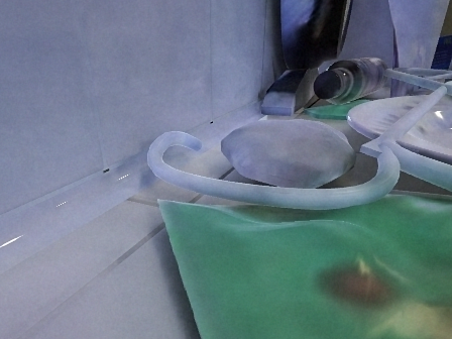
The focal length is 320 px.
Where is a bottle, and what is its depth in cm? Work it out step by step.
Pixel: (357, 73)
Opposite edges: (355, 58), (359, 97)
Span in pixels = √((359 - 355)² + (97 - 58)²) = 39 px
Real span ≈ 3.9 cm
Depth = focal length · real span / span in pixels = 320 · 3.9 / 39 = 32.0 cm
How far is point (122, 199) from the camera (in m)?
0.145
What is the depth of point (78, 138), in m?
0.131
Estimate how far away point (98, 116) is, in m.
0.138
